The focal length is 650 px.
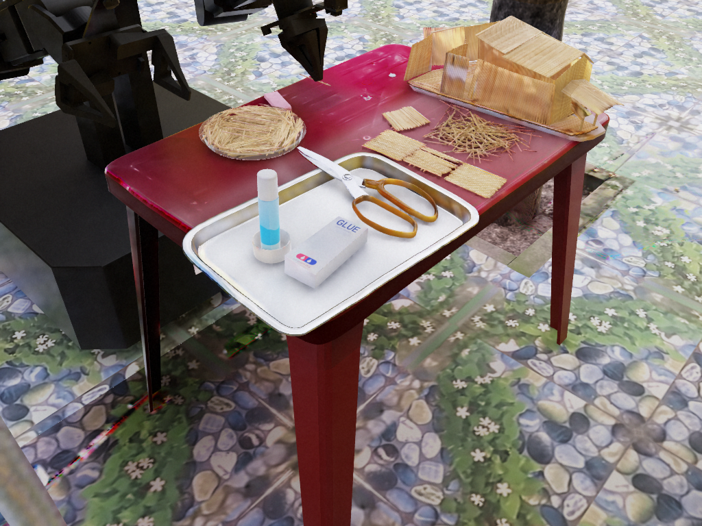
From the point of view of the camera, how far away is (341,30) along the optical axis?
8.766ft

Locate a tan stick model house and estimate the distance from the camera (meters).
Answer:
[515, 77], 0.973 meters

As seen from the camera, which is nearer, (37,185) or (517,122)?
(517,122)

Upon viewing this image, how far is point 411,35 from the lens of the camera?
2.64m

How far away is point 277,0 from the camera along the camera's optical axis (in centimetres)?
94.9

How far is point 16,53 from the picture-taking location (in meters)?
0.88

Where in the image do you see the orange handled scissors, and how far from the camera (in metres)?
(357, 181), 0.840 metres

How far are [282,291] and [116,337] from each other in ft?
2.20

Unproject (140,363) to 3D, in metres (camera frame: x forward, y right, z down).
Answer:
(1.280, -0.416, 0.198)

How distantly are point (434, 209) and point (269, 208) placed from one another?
0.23m

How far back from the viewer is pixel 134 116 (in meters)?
1.36

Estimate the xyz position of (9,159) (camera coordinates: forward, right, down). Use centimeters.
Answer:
(139.9, -73.7, -22.4)

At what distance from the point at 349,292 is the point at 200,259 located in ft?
0.55

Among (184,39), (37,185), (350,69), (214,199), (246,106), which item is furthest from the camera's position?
(184,39)

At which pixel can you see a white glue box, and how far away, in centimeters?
[316,261], 70.3 centimeters

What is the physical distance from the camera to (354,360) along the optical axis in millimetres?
766

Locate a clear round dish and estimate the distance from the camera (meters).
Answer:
(269,155), 0.905 meters

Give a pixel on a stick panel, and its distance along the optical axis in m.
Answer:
(439, 164), 0.900 m

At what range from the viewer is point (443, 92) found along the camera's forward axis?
1.06 metres

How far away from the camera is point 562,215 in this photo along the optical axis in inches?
46.56

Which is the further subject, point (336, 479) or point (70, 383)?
point (70, 383)

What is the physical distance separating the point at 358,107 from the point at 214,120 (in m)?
0.23
